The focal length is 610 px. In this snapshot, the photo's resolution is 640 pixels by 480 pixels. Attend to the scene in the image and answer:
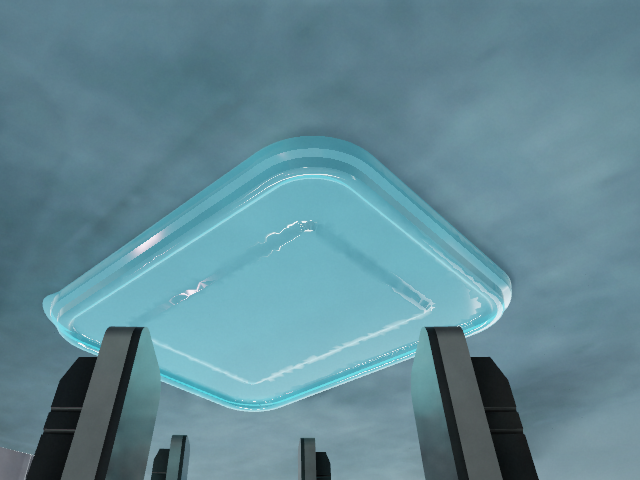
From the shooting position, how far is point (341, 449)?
1.156ft

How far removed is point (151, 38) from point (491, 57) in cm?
7.9

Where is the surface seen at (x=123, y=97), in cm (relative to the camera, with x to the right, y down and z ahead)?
(-4.9, -3.6, 15.1)

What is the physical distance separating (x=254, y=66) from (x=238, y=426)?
22.8 centimetres

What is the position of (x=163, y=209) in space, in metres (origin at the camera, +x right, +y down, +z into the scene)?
(-0.048, -0.009, 0.185)

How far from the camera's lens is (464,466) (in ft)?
0.306

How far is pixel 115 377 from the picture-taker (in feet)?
0.336

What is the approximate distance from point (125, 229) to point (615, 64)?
0.144 meters

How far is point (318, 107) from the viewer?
155mm

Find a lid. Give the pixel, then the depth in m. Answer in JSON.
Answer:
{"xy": [328, 240], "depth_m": 0.186}

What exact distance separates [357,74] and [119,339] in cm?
8.3

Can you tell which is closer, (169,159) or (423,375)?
(423,375)

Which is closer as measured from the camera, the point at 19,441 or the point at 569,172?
the point at 569,172

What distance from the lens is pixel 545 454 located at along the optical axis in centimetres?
36.3

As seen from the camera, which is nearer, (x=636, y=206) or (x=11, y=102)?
(x=11, y=102)

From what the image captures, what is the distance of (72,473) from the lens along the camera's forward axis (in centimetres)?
9.0

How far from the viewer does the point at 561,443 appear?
1.144 ft

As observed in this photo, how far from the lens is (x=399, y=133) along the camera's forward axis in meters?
0.163
